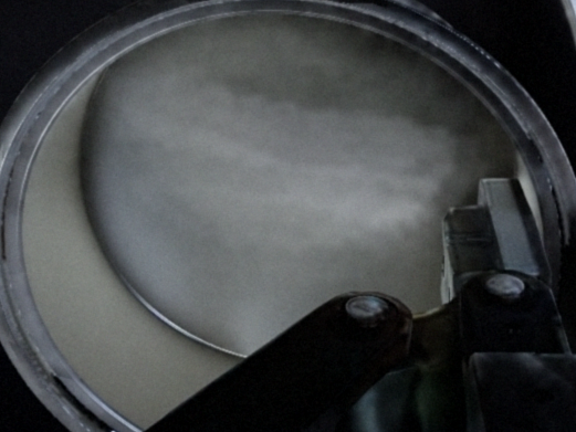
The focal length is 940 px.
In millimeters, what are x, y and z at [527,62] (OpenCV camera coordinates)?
(82, -52, 316)

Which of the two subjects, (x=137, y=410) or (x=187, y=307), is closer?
(x=137, y=410)

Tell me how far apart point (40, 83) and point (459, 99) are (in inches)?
3.07

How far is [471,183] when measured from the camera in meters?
0.185

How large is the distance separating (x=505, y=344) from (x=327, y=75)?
8.0 centimetres

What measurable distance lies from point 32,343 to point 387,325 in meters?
0.077

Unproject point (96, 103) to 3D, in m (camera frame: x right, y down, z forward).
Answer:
(-0.037, -0.022, 0.184)

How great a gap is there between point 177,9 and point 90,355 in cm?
7.2

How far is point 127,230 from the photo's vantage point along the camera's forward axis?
19.6cm

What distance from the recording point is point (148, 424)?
179 millimetres

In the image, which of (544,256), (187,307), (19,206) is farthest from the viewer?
(187,307)

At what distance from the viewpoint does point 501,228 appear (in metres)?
0.145

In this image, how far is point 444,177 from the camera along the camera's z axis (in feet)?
0.607

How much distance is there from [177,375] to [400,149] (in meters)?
0.065

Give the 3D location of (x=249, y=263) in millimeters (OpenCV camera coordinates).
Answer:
(-8, 10, 197)

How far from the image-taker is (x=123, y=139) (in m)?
0.187

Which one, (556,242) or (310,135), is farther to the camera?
(310,135)

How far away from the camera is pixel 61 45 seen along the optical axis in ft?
1.154

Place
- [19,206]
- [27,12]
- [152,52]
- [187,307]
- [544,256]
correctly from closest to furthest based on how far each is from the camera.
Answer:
[544,256], [19,206], [152,52], [187,307], [27,12]

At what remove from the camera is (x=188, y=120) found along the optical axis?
18.4 cm

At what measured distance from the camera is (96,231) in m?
0.197

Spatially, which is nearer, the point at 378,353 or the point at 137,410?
the point at 378,353
